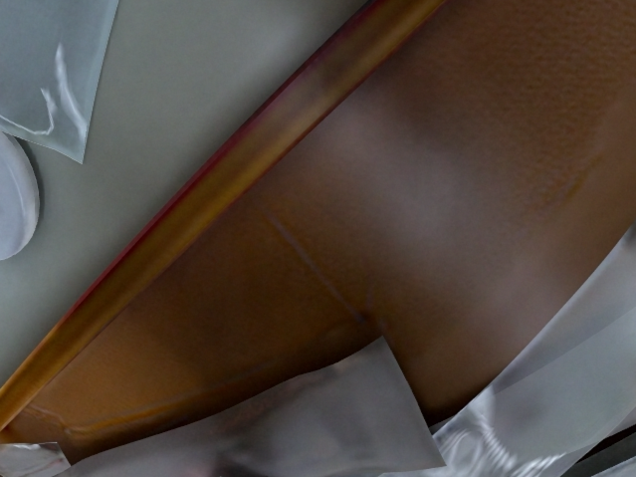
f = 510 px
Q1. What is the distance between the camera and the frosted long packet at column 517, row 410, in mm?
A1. about 113 millimeters

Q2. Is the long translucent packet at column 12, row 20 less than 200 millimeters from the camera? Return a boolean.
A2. true

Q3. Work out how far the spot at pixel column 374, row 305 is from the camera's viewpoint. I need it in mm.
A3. about 118 millimeters

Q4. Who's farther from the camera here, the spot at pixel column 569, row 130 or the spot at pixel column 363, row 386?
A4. the spot at pixel column 363, row 386

